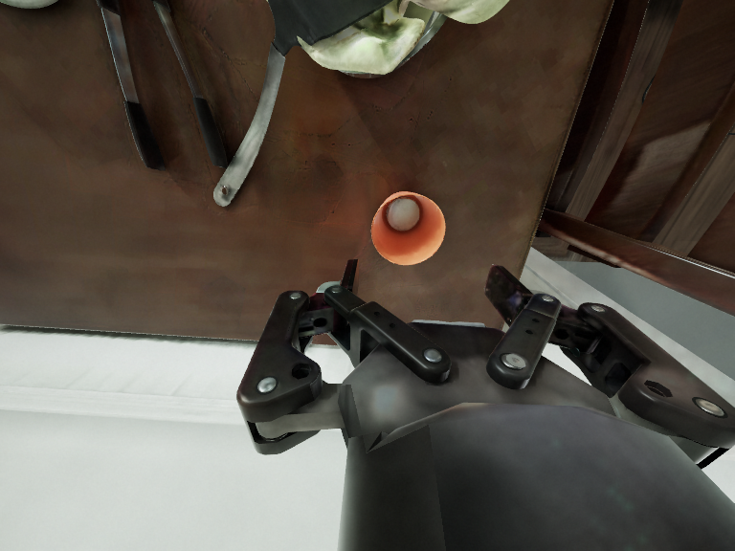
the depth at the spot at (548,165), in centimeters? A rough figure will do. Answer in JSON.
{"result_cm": 29}
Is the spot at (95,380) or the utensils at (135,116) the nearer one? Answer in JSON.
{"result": "utensils at (135,116)"}
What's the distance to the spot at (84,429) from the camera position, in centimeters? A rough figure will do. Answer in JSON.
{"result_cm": 33}
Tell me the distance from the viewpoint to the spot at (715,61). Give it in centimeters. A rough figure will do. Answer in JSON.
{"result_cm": 20}
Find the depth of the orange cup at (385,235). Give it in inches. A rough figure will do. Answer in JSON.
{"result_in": 12}
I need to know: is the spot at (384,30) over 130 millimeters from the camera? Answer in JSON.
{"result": true}
